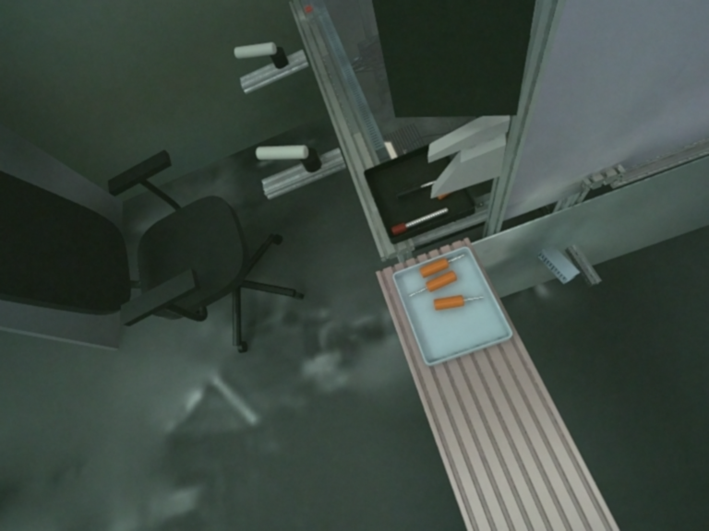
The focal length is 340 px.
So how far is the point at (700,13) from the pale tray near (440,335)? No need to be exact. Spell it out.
sixty-five centimetres
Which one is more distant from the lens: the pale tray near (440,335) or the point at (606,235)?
the point at (606,235)
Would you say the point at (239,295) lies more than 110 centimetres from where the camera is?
yes
